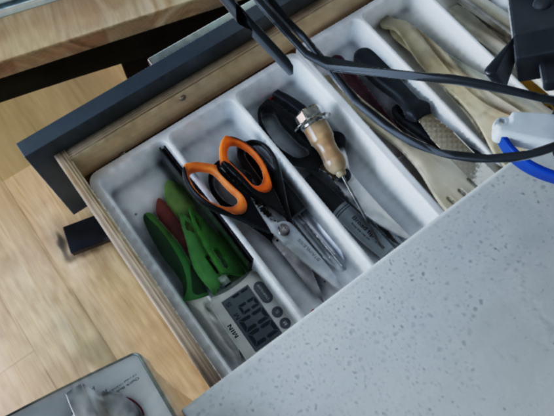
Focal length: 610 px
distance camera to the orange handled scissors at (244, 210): 65 centimetres
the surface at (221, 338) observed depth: 64 centimetres
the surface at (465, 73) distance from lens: 74 centimetres
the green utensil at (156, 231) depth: 68 centimetres
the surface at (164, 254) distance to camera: 67 centimetres
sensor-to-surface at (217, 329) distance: 65 centimetres
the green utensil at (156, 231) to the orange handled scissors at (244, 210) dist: 11 centimetres
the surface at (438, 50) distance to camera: 76 centimetres
